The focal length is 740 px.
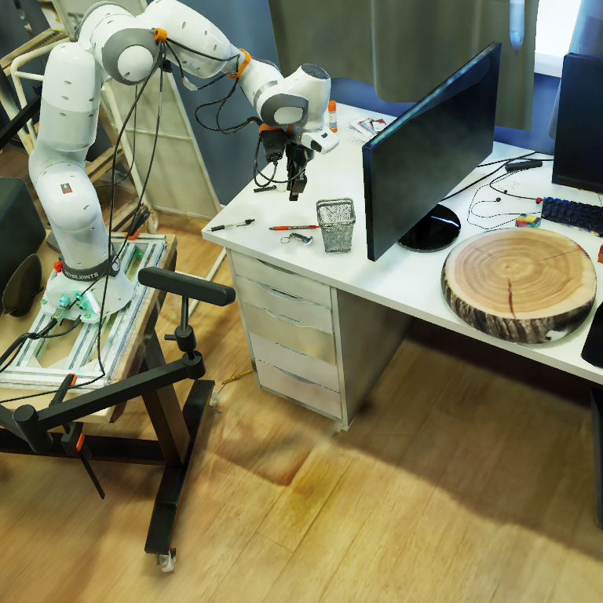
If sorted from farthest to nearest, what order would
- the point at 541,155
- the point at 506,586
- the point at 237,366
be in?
the point at 237,366
the point at 541,155
the point at 506,586

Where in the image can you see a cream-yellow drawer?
[266, 320]

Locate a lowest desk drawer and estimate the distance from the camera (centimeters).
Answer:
(273, 378), 250.6 centimeters

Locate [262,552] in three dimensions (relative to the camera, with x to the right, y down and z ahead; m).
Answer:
(-0.115, 0.745, 2.202)

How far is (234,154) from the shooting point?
9.779 feet

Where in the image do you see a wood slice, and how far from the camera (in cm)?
(543, 306), 169.6 cm

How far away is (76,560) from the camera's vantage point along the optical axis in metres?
2.233

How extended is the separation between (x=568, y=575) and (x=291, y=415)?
98.2cm

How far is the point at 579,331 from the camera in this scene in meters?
1.737

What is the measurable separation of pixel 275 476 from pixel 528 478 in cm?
79.0

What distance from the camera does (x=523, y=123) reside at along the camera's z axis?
208.2cm

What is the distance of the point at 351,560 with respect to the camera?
216.0 centimetres

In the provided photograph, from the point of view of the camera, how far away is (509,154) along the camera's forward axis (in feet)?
7.340

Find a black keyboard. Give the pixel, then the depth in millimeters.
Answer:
(560, 208), 2013 millimeters

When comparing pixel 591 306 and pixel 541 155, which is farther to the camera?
pixel 541 155

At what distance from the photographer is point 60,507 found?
236.4cm

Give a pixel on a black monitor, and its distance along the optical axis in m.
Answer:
[462, 106], 1.830 m

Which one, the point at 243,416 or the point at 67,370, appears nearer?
the point at 67,370

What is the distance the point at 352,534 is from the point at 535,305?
94.1 centimetres

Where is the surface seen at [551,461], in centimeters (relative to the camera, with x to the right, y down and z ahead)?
(78.6, 50.2, 232.9)

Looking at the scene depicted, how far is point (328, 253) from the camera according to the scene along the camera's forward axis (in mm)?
1988

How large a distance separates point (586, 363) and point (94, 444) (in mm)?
1490
